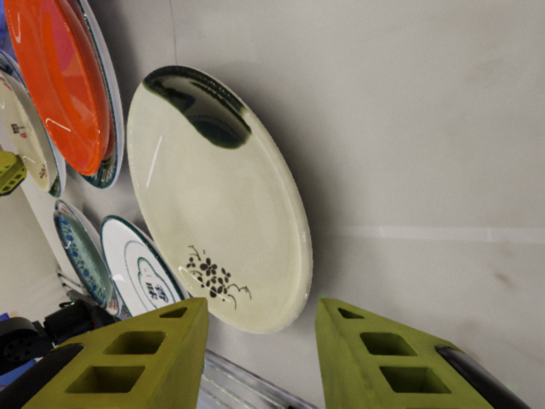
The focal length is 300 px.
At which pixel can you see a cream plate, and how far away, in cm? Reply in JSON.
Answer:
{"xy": [208, 214], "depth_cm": 19.1}

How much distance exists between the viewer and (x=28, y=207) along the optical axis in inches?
30.75

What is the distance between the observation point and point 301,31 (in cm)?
11.2

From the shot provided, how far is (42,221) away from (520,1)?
2.901 ft

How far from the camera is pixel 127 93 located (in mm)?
217

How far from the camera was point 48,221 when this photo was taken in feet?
2.150

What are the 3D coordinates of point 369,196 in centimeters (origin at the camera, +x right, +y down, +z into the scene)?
(3.8, -0.3, 11.8)

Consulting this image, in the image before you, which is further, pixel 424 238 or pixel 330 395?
pixel 424 238

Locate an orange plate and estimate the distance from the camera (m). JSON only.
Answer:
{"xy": [46, 54], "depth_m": 0.259}

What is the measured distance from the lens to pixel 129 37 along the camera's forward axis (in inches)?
7.50

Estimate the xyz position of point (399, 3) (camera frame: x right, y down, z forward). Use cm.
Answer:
(3.8, -5.9, 8.9)

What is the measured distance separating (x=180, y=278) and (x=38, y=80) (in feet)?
0.752

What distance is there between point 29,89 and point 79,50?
14.7 centimetres

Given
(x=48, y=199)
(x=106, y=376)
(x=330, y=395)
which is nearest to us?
(x=106, y=376)

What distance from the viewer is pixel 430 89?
0.092m

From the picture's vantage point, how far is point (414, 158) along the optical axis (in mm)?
102

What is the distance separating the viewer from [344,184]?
12.4 cm

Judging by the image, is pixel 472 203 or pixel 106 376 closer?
pixel 106 376
